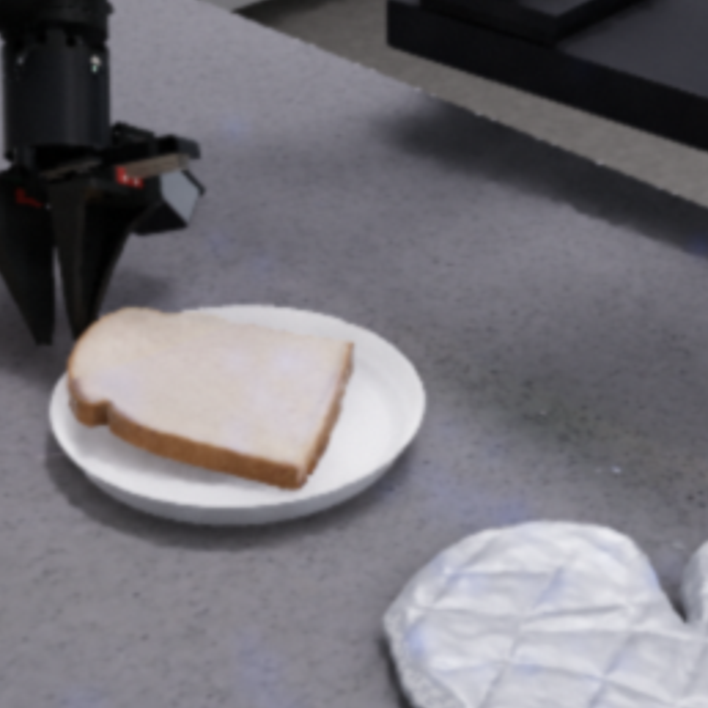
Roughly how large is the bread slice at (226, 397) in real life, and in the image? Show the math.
Physical size ≈ 14.0 cm
Endpoints: (68, 368), (339, 419)
Apparent size = √((339 − 68)² + (419 − 368)²) = 276 px
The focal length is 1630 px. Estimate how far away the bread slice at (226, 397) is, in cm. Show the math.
Depth = focal length × physical size ÷ apparent size = 1630 × 14.0 ÷ 276 = 82.7 cm
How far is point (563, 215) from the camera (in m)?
1.011
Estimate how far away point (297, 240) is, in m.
1.000
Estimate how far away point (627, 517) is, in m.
0.766
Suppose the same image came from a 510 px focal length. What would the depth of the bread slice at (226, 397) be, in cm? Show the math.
Depth = focal length × physical size ÷ apparent size = 510 × 14.0 ÷ 276 = 25.9 cm
